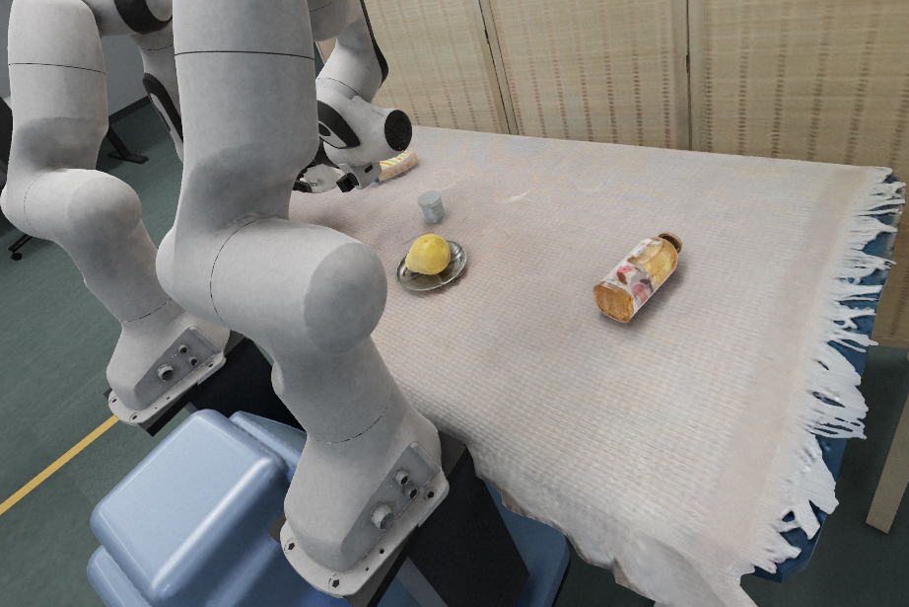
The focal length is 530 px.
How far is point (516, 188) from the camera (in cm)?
112.8
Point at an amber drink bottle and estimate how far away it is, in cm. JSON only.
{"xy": [641, 281], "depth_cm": 75.4}
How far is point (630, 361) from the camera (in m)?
0.719
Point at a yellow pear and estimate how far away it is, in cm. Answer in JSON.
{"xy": [430, 247], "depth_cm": 93.0}
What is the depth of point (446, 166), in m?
1.286
